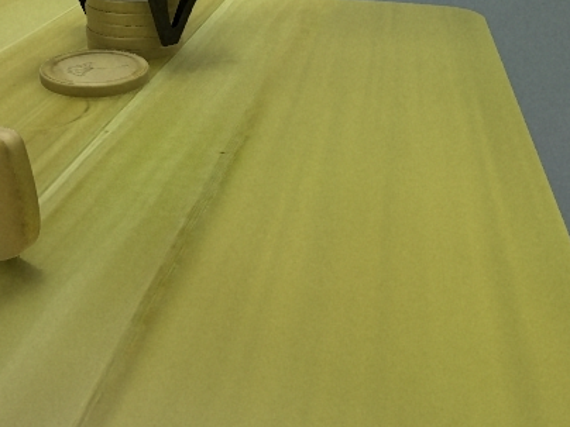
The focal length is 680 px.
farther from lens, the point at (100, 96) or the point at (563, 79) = The point at (563, 79).
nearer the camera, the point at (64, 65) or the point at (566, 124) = The point at (64, 65).
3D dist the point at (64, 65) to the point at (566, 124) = 0.562 metres.
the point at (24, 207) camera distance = 0.266 metres.
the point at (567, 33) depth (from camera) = 0.739 metres.
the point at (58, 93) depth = 0.453 metres.
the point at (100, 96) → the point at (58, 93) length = 0.030 metres.
